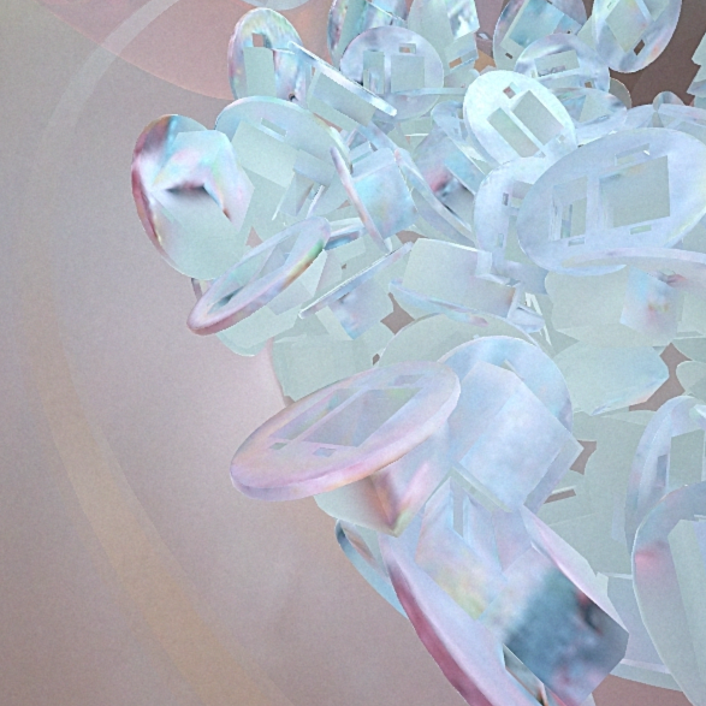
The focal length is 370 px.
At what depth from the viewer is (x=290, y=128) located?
0.250 feet

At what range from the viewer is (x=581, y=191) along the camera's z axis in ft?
0.250

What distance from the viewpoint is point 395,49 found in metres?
0.111

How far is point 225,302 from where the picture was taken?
70 millimetres

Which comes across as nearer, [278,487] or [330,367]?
[278,487]

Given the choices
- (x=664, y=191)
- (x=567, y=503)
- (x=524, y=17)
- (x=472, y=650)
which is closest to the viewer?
(x=472, y=650)

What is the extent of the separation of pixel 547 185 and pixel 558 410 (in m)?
0.050

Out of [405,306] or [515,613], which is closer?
[515,613]

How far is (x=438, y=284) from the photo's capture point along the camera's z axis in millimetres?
73

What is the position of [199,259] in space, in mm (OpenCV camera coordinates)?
(-33, -21, 81)

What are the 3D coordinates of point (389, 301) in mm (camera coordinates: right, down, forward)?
(9, -13, 88)

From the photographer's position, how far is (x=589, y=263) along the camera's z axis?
64 mm

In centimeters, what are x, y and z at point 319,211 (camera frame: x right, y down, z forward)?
(-0.9, -3.9, 9.9)

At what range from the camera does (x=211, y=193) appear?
67 mm

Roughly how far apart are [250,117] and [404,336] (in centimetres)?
5.7

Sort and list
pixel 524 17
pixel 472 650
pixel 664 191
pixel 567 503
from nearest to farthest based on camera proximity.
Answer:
pixel 472 650 → pixel 664 191 → pixel 567 503 → pixel 524 17

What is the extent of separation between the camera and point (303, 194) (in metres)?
0.086

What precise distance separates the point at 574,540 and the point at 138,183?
0.119 meters

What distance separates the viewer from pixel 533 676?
4.3cm

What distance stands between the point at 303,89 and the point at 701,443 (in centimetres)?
13.2

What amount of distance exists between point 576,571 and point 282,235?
77mm

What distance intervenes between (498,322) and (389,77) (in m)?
0.096

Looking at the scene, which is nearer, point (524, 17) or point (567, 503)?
point (567, 503)
